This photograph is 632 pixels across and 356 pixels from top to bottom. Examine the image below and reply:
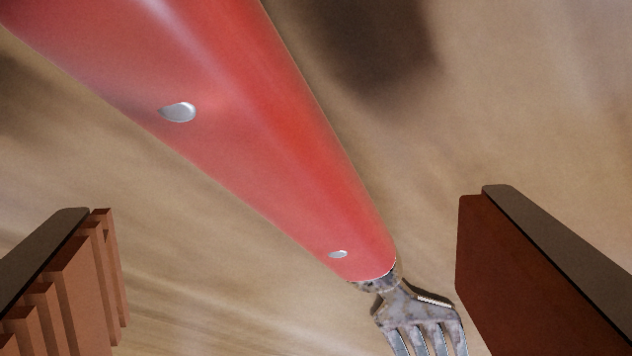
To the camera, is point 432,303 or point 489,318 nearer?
point 489,318

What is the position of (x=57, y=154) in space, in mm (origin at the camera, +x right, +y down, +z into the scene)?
(-40, -4, 85)

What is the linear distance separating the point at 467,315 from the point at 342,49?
0.129m

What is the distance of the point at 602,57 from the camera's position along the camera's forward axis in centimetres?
7.3

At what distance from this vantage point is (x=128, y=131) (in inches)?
3.19

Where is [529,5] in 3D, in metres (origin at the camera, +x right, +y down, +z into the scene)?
(0.025, -0.020, 0.065)

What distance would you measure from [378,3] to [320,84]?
0.050 feet

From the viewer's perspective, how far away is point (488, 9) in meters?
0.065

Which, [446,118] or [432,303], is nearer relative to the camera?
[446,118]

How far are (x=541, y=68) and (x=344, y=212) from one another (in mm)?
33

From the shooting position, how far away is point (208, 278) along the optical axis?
0.133m

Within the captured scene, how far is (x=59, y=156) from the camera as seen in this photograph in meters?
0.086

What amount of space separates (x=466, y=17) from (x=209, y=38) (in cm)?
3.6

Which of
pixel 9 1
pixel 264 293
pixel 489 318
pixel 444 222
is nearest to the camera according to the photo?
pixel 9 1

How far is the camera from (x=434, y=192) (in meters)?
0.103

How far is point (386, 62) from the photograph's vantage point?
7.2 centimetres

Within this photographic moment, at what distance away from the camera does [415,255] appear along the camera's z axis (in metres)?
0.129
